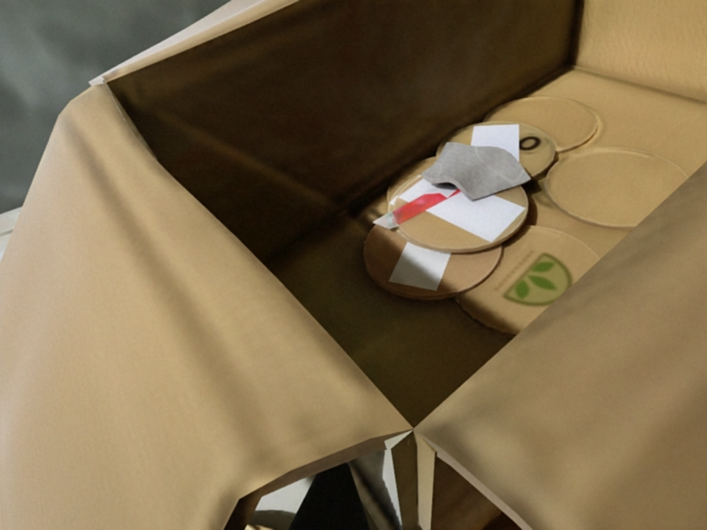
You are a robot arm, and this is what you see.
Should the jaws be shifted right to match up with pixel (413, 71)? yes
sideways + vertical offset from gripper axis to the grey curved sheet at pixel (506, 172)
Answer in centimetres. right: 6.9, up: 3.6
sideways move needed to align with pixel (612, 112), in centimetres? right: 13.7
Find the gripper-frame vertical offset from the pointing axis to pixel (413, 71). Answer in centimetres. up: 7.6
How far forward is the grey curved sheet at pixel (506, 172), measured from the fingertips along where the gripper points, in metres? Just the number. 0.127
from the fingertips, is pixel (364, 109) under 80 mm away no
